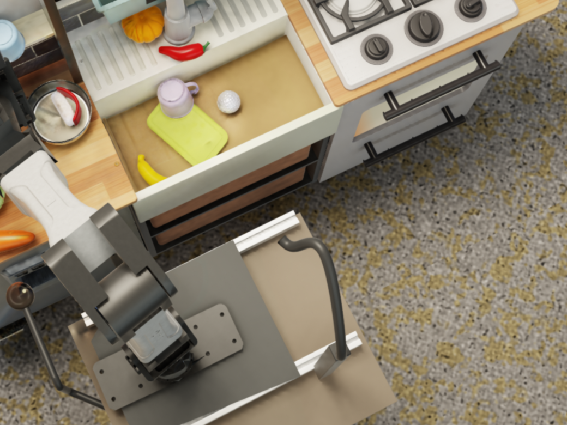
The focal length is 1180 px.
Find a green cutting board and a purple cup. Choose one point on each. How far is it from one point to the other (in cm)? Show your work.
Green cutting board: at (194, 130), depth ≈ 180.9 cm
Purple cup: at (170, 101), depth ≈ 177.9 cm
Difference in the image plane ≈ 5.6 cm
Depth difference = 180.9 − 177.9 = 3.0 cm
Total distance = √(difference in the image plane² + depth difference²) = √(5.6² + 3.0²) = 6.4 cm
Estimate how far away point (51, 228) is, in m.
1.263
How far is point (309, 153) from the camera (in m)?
2.079
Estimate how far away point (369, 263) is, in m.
2.210
